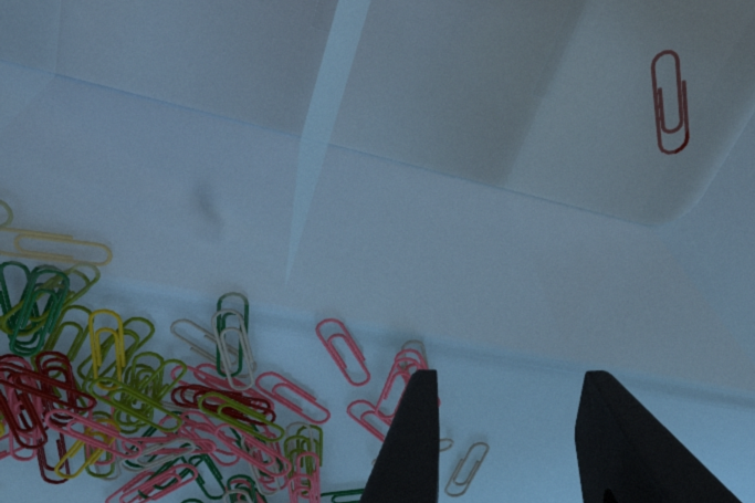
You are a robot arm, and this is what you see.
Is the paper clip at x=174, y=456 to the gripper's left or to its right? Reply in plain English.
Pretty sure it's left.
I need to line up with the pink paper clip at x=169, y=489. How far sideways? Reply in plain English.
From here, 92 mm to the left.
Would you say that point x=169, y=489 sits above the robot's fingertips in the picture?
No.
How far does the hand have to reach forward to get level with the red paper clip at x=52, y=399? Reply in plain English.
Approximately 55 mm.
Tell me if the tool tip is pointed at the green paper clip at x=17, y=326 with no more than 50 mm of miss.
no
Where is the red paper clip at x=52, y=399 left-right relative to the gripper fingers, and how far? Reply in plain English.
113 mm to the left or so.
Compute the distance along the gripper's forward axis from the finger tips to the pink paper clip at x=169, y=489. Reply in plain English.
About 59 mm along the axis.
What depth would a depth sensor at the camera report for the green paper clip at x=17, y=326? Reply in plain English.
Approximately 157 mm.
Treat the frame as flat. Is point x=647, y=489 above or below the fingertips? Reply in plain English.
In the frame, point x=647, y=489 is below the fingertips.
